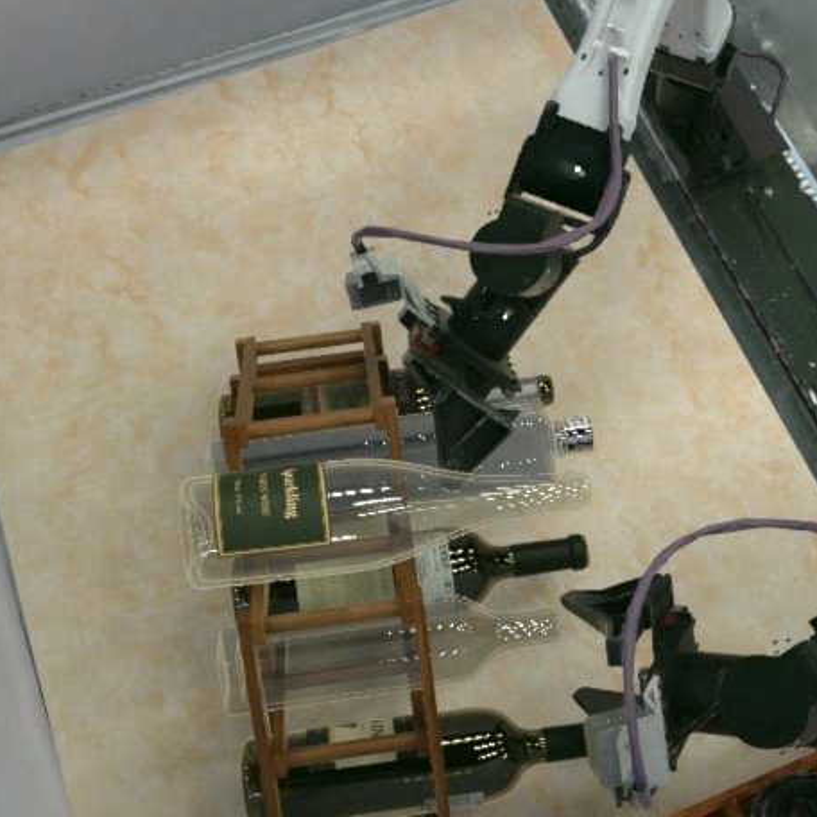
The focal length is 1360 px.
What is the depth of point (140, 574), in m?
1.22
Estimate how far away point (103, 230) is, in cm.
139.0
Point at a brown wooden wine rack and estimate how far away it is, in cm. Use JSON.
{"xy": [271, 764], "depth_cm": 97.5}
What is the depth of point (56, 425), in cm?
128.7
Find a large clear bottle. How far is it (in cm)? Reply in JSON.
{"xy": [251, 547], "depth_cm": 95.5}
